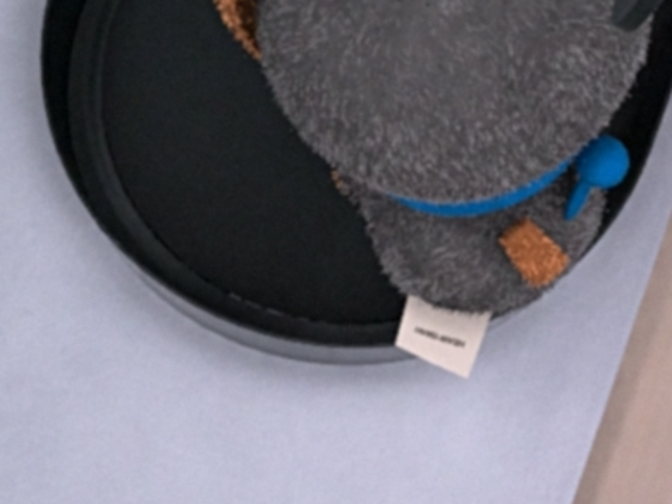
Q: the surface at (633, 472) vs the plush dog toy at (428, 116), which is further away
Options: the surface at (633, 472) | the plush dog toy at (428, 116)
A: the surface at (633, 472)
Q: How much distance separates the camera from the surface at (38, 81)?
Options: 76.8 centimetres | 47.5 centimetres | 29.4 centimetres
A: 29.4 centimetres
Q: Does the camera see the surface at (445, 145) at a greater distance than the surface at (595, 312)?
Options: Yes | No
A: No
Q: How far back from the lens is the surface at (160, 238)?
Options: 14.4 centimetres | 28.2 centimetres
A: 28.2 centimetres
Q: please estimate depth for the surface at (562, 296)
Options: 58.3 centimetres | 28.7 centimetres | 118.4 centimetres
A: 28.7 centimetres
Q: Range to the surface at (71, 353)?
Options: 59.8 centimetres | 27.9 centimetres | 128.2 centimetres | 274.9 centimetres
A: 27.9 centimetres
